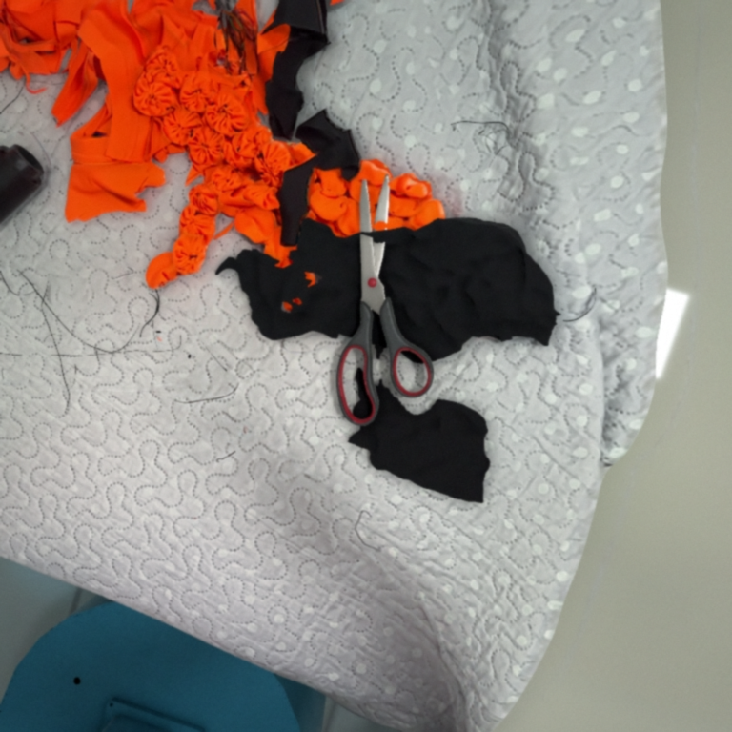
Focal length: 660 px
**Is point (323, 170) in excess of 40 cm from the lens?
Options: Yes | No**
Yes

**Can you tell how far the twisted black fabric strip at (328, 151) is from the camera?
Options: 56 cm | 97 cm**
56 cm

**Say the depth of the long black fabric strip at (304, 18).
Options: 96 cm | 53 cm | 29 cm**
53 cm

